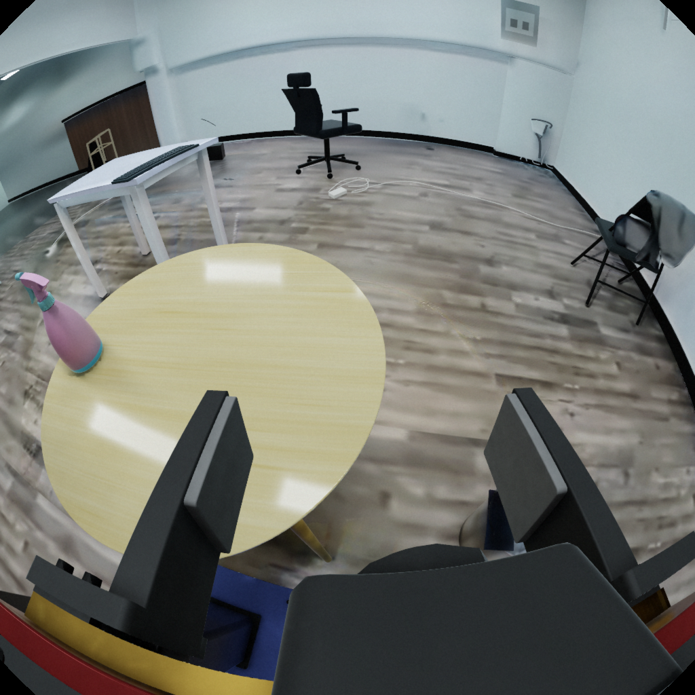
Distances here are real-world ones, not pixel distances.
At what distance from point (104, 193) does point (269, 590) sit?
1.71 metres

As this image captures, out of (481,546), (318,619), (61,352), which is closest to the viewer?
(318,619)

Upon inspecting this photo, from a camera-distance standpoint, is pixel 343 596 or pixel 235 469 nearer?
pixel 343 596

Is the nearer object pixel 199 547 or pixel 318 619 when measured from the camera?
pixel 318 619

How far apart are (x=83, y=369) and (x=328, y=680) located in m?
0.59

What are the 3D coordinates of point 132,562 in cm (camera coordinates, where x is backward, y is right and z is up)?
(-4.1, -4.0, -4.0)

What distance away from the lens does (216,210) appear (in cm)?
160.2

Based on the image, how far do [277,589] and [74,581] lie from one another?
1.00 m

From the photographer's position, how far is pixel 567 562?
0.02 meters

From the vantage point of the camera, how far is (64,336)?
361 millimetres

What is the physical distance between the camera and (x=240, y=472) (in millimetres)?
85

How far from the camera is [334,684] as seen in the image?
0.38 inches

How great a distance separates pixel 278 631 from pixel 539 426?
102.3 cm

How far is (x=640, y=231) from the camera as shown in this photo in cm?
114.0

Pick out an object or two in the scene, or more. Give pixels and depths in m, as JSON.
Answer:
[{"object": "grey jacket", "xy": [680, 233], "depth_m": 0.891}, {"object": "white table", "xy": [92, 185], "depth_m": 1.045}, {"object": "black keyboard", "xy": [138, 172], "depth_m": 0.977}, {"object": "folding chair", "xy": [613, 246], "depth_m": 1.296}]

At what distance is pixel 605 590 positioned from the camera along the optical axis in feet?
0.04

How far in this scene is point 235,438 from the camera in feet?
0.27

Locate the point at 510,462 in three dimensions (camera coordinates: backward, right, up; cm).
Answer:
(-8.0, 4.7, -3.3)
